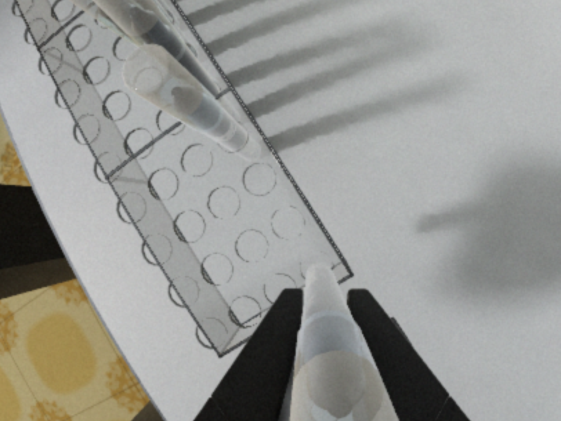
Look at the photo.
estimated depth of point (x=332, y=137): 20.8 cm
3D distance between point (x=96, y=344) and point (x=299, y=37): 98.3 cm
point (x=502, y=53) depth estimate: 20.0 cm
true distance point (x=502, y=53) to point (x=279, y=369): 20.1 cm
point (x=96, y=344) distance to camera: 99.3 cm
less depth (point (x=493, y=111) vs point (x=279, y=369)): point (x=279, y=369)
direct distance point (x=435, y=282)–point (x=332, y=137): 8.3 cm
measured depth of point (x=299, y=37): 20.9 cm
